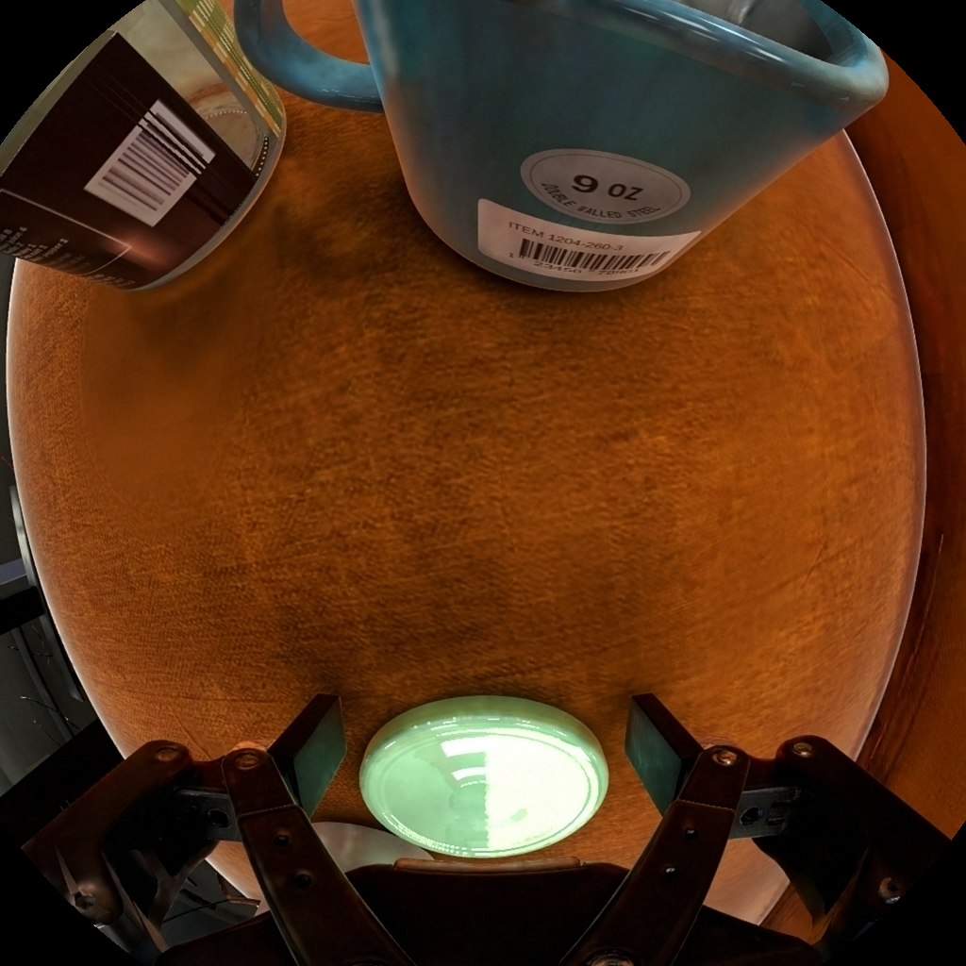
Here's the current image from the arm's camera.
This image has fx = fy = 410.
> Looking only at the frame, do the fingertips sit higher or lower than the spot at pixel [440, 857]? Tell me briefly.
In the frame, the fingertips appear higher than the spot at pixel [440, 857].
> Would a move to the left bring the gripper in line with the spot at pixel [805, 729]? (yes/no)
No
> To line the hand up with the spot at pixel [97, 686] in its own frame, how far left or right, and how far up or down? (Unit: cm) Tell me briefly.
Move 19.9 centimeters to the left and 3.0 centimeters down.
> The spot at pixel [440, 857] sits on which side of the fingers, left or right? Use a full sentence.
Compared with the jaws, the spot at pixel [440, 857] is off to the left.
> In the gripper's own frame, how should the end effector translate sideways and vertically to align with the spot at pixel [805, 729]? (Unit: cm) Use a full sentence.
It's 14.9 centimeters to the right and 4.0 centimeters down in the gripper's frame.
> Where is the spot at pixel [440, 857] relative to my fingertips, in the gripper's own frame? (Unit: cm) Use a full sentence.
Move the gripper 2.0 centimeters to the left, 9.1 centimeters down and 1.3 centimeters forward.
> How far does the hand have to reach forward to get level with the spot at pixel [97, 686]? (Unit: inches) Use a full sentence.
Along the tool axis, the spot at pixel [97, 686] sits beyond the tool tip by 0.3 inches.
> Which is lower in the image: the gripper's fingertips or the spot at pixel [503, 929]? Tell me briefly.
The spot at pixel [503, 929] is lower in the image.
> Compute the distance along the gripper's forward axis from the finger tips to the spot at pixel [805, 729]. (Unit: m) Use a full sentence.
The along-axis distance from the fingertips to the spot at pixel [805, 729] works out to 0.007 meters.
